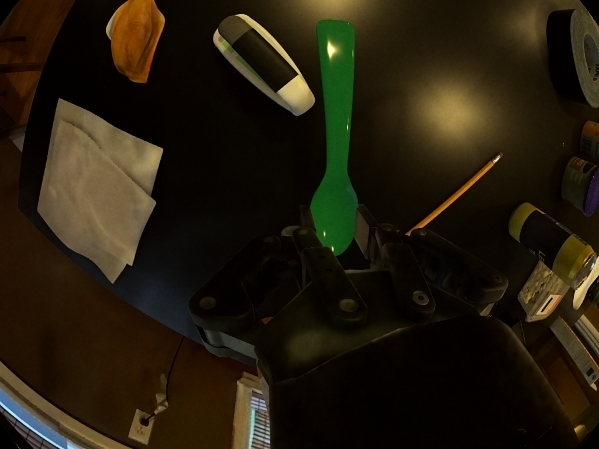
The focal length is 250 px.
Q: distance left right from fingers to the yellow drink can at (538, 237) in inches? Tell me briefly.
A: 11.3 inches to the right.
Q: Does aligning the hand with the white scrub brush involve moving right? Answer yes or no.
A: No.
Q: Which one is closer to the fingertips here, the napkins at (103, 225) or the jar at (573, 186)? Tell me briefly.
A: Should be the napkins.
Q: up or down, end-effector frame, gripper line to the white scrub brush, how far
Report lengths in inches. Tell me briefly.
A: About 3.7 inches up.
Q: Left or right: where is the orange-brown curved slice relative to the jaws? Tell me briefly.
A: The orange-brown curved slice? left.
Q: how far is the white scrub brush in front of gripper along the direction its pointing
Report lengths in inches. Tell me briefly.
A: That'd be 0.6 inches.
Q: Up or down, in the image from the gripper's camera, to point the fingers at the yellow drink can at (538, 237)? Answer in a sentence.
A: Head down to aim at the yellow drink can at (538, 237).
